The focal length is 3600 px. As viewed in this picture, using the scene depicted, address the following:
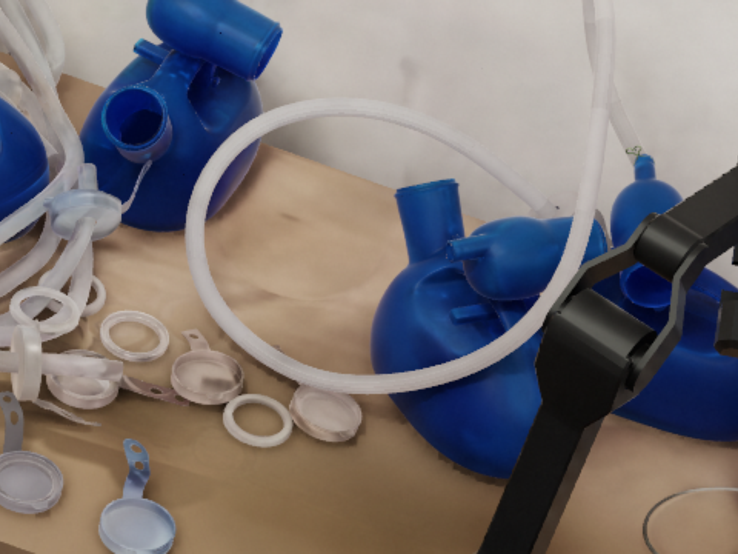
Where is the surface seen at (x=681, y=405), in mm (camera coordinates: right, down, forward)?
(269, 110, 3090)

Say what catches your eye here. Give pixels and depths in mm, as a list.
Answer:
- white tube (603, 28): 2913 mm
- large cap (23, 479): 2902 mm

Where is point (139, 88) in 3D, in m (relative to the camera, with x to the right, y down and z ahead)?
(-0.196, -0.161, 3.067)

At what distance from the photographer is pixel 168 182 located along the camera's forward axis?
3131 mm

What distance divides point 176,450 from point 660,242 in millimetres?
554

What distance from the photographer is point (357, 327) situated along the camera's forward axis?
313.9 centimetres

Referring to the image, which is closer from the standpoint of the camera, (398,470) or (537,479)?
(537,479)

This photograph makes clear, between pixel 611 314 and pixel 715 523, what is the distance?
51.7cm

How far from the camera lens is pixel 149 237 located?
10.393 feet

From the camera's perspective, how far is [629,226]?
303.9cm

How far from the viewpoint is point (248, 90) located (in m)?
3.22

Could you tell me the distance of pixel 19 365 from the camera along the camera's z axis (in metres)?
2.92

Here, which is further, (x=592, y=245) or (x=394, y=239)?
(x=394, y=239)

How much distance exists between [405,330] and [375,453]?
10.7cm

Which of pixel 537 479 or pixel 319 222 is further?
pixel 319 222

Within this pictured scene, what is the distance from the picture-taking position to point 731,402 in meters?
3.09

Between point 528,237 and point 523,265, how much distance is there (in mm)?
24

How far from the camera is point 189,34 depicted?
10.260 ft
